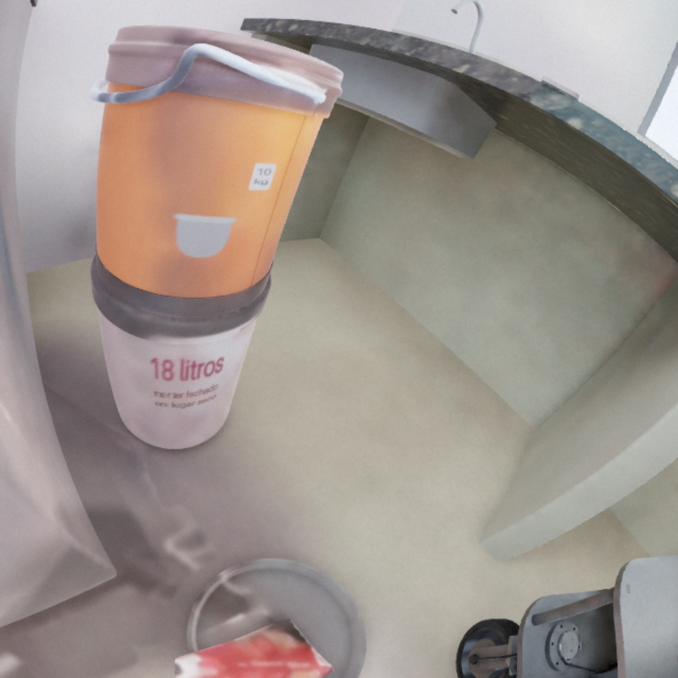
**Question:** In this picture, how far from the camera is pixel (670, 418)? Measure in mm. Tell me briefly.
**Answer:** Pixel (670, 418) sits 358 millimeters from the camera.

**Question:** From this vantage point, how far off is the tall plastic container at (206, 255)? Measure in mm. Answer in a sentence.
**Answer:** The range from the camera to the tall plastic container at (206, 255) is 348 millimeters.

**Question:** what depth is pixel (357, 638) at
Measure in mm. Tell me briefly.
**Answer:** Pixel (357, 638) has a depth from the camera of 432 millimeters.

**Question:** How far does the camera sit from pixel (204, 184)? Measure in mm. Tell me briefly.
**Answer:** The photo places pixel (204, 184) at a depth of 289 millimeters.

